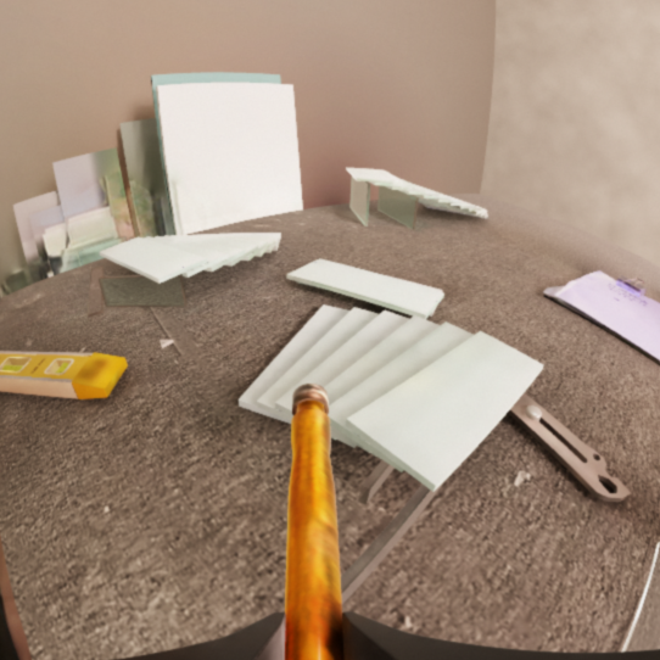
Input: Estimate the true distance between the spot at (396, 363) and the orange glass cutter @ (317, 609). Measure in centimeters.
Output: 19.2 centimeters
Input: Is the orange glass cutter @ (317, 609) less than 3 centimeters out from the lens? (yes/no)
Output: no
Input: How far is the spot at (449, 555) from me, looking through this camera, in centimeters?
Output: 15.6 centimeters
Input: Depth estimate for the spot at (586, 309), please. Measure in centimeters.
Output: 40.4 centimeters
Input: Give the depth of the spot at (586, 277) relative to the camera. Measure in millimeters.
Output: 506 millimeters
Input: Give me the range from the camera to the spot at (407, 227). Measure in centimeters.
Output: 66.7 centimeters
